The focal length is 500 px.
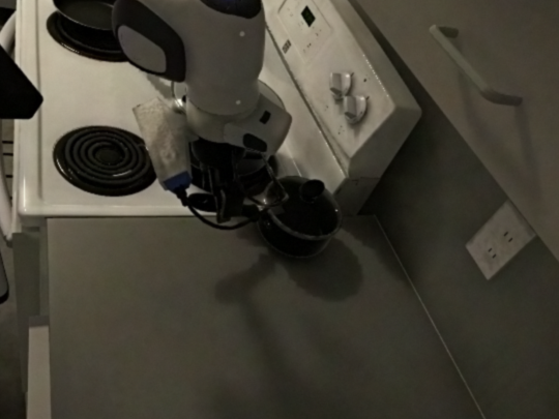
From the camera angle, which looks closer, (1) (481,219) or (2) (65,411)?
(2) (65,411)

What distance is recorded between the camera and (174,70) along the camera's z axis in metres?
0.544

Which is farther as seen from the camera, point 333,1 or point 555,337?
point 333,1

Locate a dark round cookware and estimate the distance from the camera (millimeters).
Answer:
(316, 215), 867 millimeters

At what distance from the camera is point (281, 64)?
118.3cm

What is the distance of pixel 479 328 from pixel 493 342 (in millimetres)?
32

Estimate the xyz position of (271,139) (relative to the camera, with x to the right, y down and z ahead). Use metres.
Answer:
(-0.009, -0.084, 0.593)

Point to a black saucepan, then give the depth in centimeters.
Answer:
(263,222), 88.4 centimeters

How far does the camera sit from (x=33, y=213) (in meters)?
0.775

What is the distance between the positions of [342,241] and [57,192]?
52.6cm

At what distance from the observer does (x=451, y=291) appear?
2.850ft

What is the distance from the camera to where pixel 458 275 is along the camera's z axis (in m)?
0.856

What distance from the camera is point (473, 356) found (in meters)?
0.826

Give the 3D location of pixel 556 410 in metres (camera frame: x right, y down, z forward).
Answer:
(0.386, 0.280, 0.696)

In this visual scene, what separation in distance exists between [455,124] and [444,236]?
479mm

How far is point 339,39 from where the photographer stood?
3.245 feet

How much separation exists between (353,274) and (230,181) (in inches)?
14.31

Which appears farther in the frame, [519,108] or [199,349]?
[199,349]

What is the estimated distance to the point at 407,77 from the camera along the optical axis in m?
0.973
